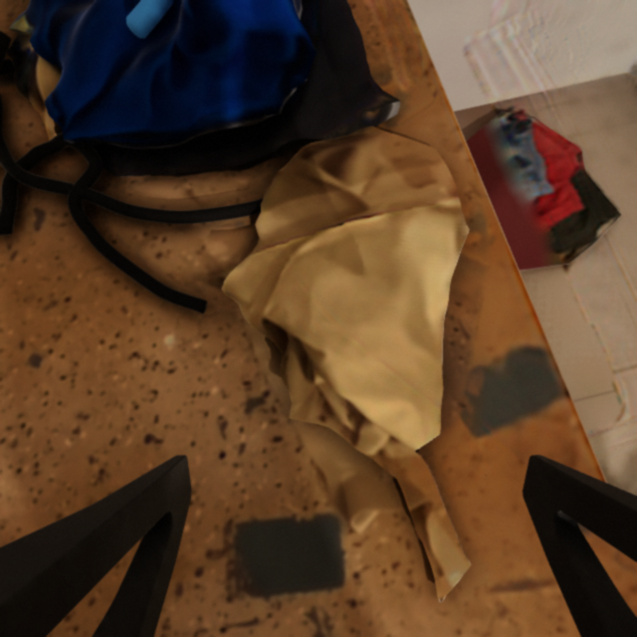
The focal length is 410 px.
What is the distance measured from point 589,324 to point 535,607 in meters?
1.021

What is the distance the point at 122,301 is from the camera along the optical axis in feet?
0.672

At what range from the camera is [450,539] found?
18.0 centimetres

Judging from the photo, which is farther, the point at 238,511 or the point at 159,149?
the point at 159,149

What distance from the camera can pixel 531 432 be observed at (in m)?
0.195

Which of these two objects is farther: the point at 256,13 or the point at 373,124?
the point at 373,124

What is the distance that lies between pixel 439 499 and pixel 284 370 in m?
0.090

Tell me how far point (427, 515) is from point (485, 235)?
0.141 metres

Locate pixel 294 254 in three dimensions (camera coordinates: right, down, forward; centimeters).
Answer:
(-1.1, -3.0, 19.1)

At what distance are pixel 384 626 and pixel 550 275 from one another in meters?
1.056

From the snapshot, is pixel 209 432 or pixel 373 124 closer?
pixel 209 432

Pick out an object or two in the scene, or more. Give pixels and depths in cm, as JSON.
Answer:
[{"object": "beige fabric scrap", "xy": [344, 334], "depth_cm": 17.8}, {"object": "dark cloth", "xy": [337, 105], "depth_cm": 20.6}, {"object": "black cord", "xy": [25, 163], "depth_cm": 21.1}]

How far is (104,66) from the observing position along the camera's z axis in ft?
0.662

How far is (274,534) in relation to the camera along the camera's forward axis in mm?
185

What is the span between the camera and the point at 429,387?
180 millimetres

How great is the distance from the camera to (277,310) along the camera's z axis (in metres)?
0.186

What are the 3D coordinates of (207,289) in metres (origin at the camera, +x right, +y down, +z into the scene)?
(-0.056, -0.015, 0.207)

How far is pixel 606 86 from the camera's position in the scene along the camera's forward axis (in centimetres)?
114.7
